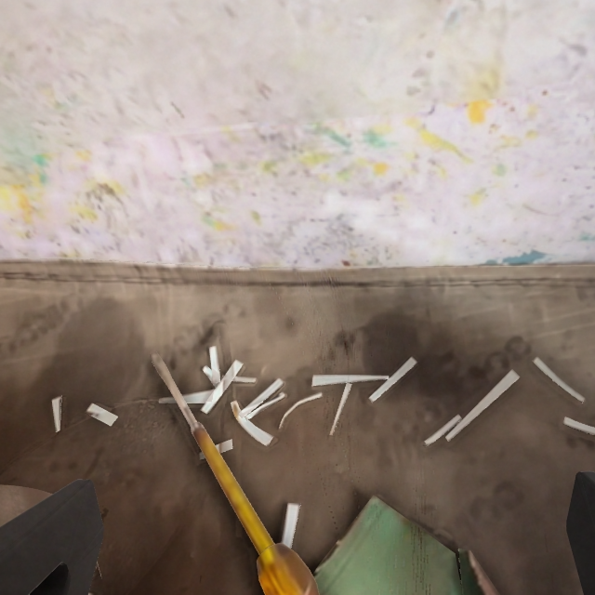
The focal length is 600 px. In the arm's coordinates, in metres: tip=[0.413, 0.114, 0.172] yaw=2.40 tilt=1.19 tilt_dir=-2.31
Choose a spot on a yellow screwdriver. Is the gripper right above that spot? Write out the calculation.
Yellow screwdriver: at (271, 572)
Spot straight below the gripper: below the image
Offset right in the image ≈ -0.021 m
Offset up in the image ≈ 0.021 m
Image right, in the arm's axes = (cos(yaw), sin(yaw)) = (cos(2.40), sin(2.40)) = (-0.737, 0.675)
Image up, in the arm's axes = (-sin(yaw), cos(yaw)) = (-0.675, -0.737)
Move = offset right × image right + offset up × image up = -0.021 × (-0.737, 0.675) + 0.021 × (-0.675, -0.737) = (0.001, -0.030) m
Goal = tip + move = (0.413, 0.114) + (0.001, -0.030) = (0.414, 0.084) m
Distance to move = √(0.001² + (-0.030)²) = 0.030 m
Lined up (within 0.02 m)? 0.030 ≥ 0.02, so no
